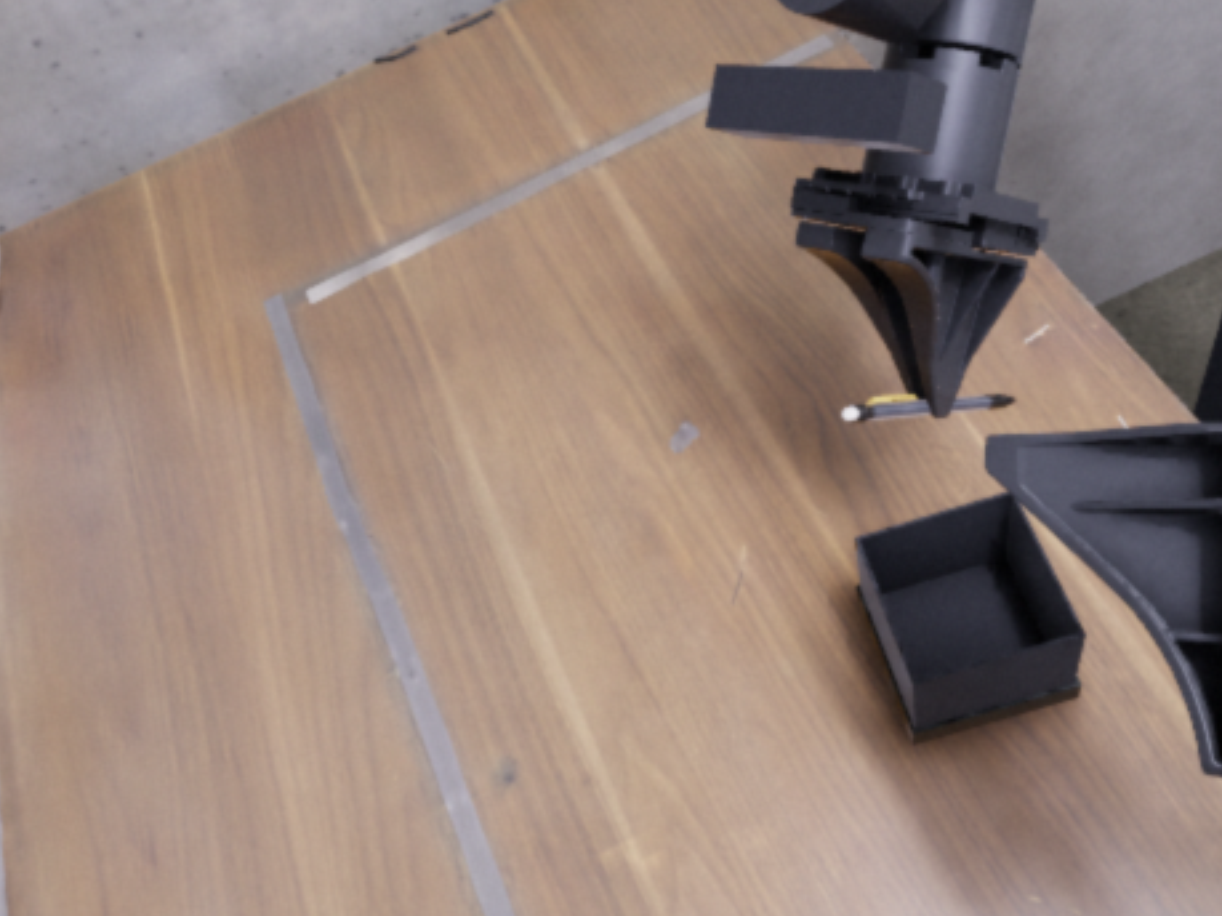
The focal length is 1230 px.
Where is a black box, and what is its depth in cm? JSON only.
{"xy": [1002, 635], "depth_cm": 65.2}
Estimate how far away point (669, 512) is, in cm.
74.9
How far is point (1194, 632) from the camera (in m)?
0.35
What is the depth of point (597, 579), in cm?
73.5
